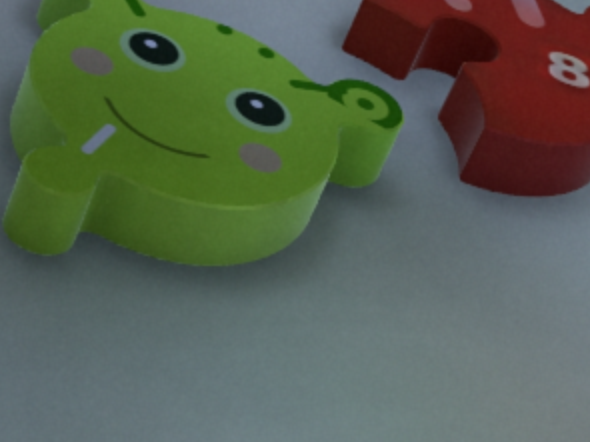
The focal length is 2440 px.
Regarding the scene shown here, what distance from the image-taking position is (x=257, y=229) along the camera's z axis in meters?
0.372

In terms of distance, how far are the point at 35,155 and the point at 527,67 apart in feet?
0.345

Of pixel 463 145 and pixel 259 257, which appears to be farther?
pixel 463 145

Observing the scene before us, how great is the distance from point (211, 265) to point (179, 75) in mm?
34

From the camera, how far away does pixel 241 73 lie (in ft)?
1.292

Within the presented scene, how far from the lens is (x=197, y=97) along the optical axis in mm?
385

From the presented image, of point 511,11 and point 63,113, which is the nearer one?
point 63,113

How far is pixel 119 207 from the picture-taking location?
0.366m

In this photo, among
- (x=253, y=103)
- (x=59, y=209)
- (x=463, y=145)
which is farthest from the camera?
(x=463, y=145)

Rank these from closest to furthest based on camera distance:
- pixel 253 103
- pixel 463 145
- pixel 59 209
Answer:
pixel 59 209, pixel 253 103, pixel 463 145

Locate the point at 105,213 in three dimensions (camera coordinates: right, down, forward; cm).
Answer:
(-2.9, -0.1, 36.7)

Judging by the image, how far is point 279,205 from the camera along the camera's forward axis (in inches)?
14.60

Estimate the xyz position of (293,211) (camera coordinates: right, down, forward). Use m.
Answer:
(0.000, -0.002, 0.375)

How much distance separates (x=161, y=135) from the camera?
0.374 meters

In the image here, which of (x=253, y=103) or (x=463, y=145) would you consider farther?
(x=463, y=145)

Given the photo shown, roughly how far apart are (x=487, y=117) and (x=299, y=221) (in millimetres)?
47

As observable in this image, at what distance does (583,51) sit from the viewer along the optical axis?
438mm

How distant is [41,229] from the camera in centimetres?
35.8

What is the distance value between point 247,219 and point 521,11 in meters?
0.094

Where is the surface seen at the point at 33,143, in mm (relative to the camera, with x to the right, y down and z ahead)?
(-40, -12, 373)

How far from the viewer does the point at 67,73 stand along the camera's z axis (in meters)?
0.378
